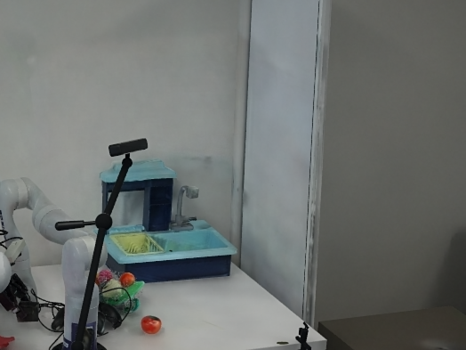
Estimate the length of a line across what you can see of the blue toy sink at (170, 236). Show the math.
True span ≈ 37.2 cm
Edge pixels: (167, 167), (172, 280)
Apparent span = √((172 − 167)² + (280 − 167)²) = 113 px
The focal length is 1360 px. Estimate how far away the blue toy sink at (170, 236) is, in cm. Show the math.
Distance = focal length × true span / apparent span = 1360 × 37.2 / 113 = 447.7 cm
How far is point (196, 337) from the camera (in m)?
3.965
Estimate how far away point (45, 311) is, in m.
4.076
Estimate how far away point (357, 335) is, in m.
4.598
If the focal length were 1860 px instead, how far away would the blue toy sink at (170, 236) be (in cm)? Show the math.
Distance = focal length × true span / apparent span = 1860 × 37.2 / 113 = 612.3 cm
